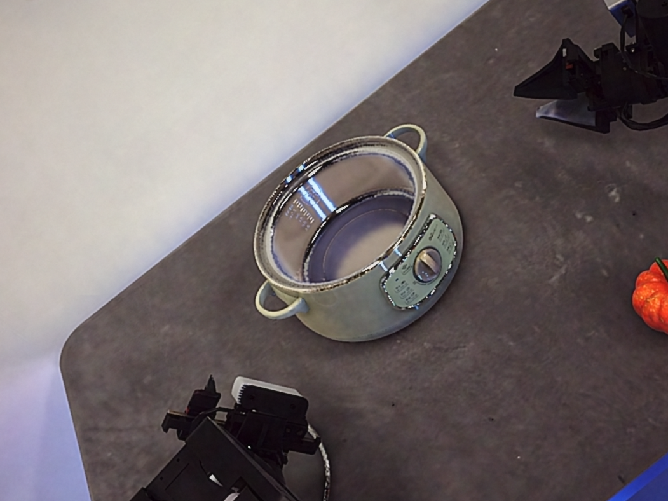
**How far into the scene is the surface at (360, 435), counting from the camera in centimeters? Number only.**
101.7

**Seen from the camera, which is farther off, the pale green pot at pixel (338, 245) or the surface at (374, 278)?**
pale green pot at pixel (338, 245)

**Is the surface at (575, 475) further back in the scene than the surface at (546, 126)? (Y/N)**
N

